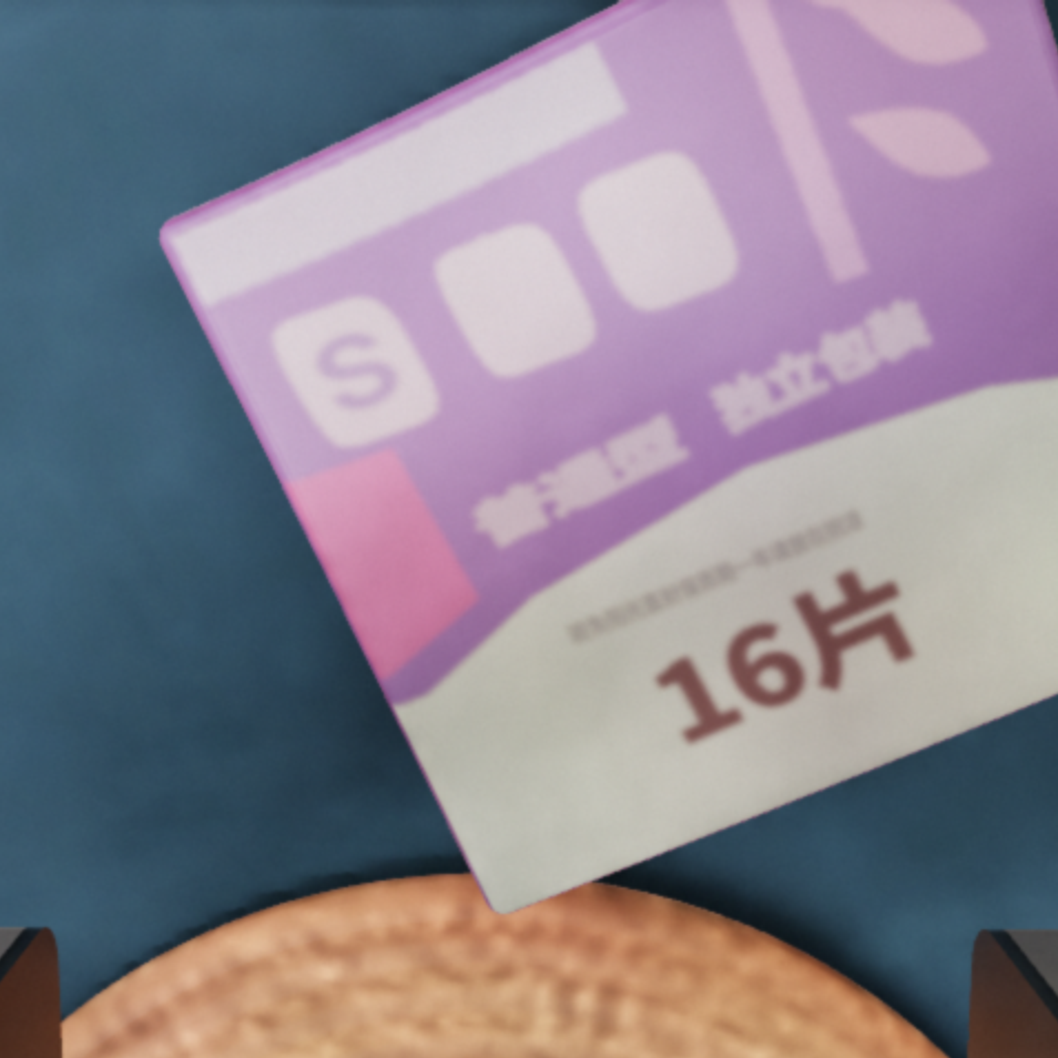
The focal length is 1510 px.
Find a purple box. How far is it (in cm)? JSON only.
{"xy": [753, 331], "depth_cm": 11.7}
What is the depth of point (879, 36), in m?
0.112
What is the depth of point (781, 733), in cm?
12.5
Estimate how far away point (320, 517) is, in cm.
12.1
